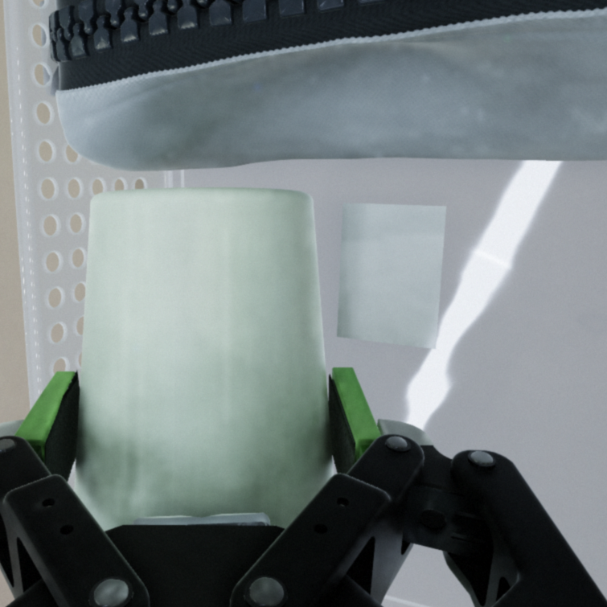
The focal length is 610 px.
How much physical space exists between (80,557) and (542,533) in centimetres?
8.6

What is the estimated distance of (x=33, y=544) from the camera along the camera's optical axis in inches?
4.29

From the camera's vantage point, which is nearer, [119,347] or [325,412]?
[119,347]

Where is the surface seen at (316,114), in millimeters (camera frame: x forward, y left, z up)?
(193, -4, 61)

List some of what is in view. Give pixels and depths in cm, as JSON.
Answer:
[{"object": "grey pencil case", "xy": [416, 40], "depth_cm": 12.8}]

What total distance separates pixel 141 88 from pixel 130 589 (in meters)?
0.115

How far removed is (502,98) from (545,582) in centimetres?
11.3

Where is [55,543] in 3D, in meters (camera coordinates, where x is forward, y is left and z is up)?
(0.108, 0.044, -0.042)

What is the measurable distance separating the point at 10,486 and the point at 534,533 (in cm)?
10.5

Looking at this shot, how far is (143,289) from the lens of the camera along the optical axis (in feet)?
0.490

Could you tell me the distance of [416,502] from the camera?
148 mm

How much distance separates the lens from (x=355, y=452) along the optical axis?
0.159 metres

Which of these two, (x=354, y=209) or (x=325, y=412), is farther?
(x=354, y=209)

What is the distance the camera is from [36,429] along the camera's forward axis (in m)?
0.150

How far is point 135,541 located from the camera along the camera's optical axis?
121mm

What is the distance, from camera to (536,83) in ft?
0.489

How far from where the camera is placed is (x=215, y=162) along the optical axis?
0.725 feet
